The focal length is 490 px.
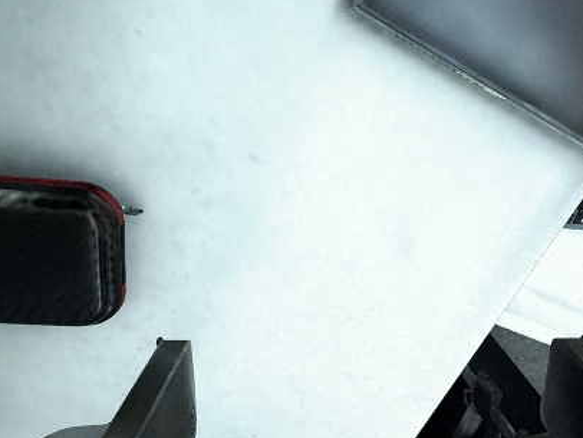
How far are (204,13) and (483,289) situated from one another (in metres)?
0.215

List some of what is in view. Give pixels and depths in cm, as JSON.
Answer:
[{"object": "small black case", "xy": [40, 280], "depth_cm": 22.6}]

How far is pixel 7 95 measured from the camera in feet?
0.746

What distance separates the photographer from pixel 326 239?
26.7 centimetres

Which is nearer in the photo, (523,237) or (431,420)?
(523,237)

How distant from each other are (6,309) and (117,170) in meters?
0.081

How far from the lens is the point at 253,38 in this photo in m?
0.227

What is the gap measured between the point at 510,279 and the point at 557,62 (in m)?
0.124

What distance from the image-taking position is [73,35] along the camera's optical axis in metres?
0.221

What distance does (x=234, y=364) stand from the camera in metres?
0.292

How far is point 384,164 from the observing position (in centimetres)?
25.5

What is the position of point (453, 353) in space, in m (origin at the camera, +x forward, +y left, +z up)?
(0.305, -0.104, -0.087)

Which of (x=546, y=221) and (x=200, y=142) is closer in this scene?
(x=200, y=142)

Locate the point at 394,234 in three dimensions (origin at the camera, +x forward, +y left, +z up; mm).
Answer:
(270, -58, -9)

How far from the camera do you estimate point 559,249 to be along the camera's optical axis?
47.0 cm

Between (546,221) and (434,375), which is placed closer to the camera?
(546,221)

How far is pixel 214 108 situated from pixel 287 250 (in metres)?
0.084

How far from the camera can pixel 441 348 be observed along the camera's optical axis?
30.2 centimetres
